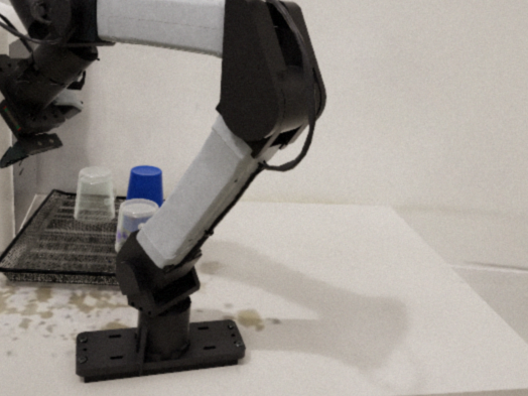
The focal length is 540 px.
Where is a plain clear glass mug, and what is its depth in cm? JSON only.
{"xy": [89, 192], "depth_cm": 96.2}
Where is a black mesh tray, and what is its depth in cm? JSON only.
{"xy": [90, 273], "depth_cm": 76.8}
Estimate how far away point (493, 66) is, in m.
1.22
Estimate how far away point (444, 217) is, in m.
1.32
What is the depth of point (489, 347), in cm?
77.5
